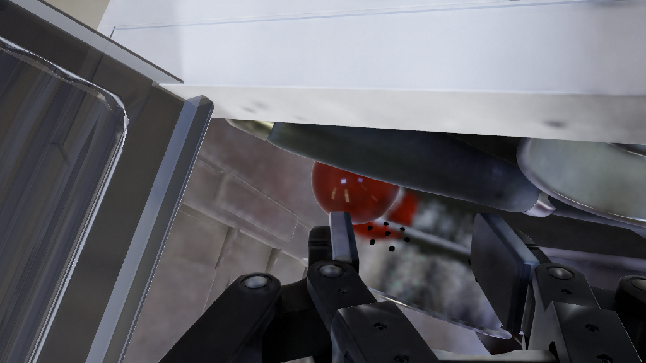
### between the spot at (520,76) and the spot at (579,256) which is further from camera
spot at (579,256)

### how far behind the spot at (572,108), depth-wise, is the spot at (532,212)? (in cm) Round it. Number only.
8

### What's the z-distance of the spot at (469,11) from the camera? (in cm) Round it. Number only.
9

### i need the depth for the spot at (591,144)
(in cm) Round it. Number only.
15

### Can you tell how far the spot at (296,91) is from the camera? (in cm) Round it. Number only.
10

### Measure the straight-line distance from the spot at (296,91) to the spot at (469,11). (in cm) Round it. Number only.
4

